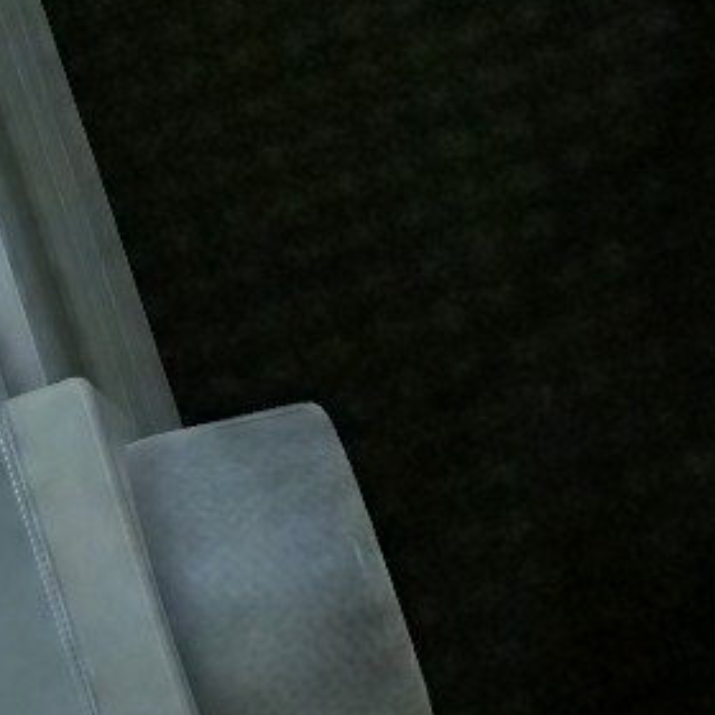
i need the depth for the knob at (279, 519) ~27.6 cm
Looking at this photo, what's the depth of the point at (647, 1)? ~91.1 cm
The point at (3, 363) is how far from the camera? ~28.6 cm
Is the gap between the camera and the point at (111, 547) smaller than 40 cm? yes
